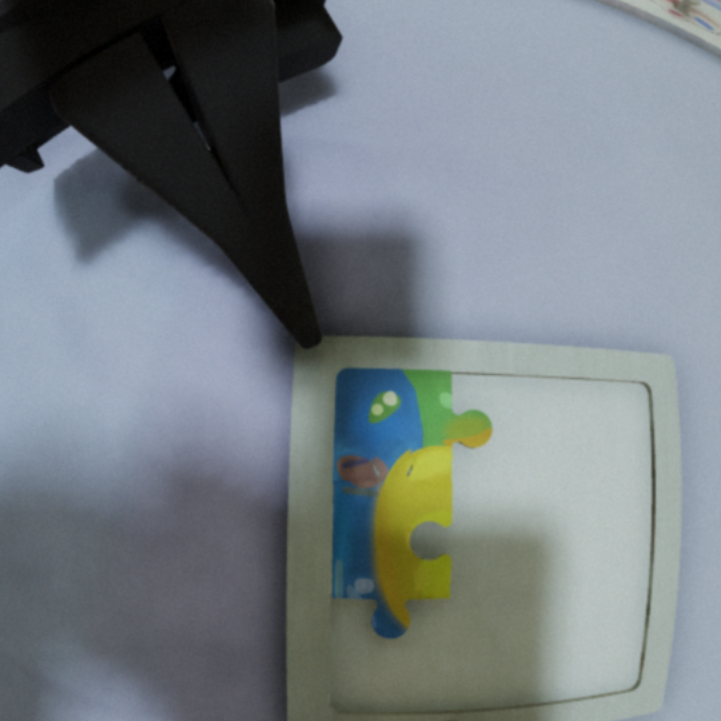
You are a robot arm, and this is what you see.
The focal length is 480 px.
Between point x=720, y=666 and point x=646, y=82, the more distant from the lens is point x=646, y=82.
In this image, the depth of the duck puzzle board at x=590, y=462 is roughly 0.12 meters.
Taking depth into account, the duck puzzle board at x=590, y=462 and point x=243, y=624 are 0.10 meters apart.
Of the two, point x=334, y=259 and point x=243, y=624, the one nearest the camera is point x=243, y=624.
